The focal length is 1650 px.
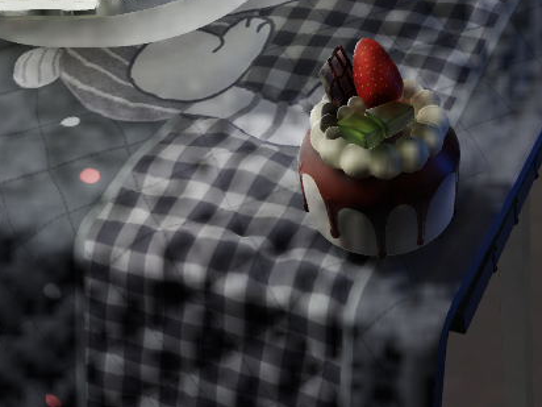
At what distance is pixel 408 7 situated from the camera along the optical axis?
81.9cm

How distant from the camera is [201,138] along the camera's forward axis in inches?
30.03

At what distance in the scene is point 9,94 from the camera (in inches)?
31.83

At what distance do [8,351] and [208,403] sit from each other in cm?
10.5

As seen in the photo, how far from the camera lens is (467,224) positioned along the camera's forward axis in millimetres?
708

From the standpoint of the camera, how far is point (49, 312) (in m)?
0.764

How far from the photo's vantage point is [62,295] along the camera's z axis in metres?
0.757

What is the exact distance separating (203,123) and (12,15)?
0.101 m

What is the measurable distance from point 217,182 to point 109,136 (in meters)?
0.065

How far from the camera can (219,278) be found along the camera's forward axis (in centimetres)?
71.4

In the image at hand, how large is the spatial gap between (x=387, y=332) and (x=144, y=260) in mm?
115

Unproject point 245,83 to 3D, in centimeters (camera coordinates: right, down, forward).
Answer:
(-1.2, -5.8, 79.2)

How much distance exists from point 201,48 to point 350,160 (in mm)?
172

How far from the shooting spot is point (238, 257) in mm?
712

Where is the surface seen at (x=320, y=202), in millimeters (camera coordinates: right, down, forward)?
(21, -1, 688)

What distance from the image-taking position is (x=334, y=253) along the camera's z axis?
0.706 metres

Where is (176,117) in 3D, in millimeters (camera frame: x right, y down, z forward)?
(-45, -41, 781)
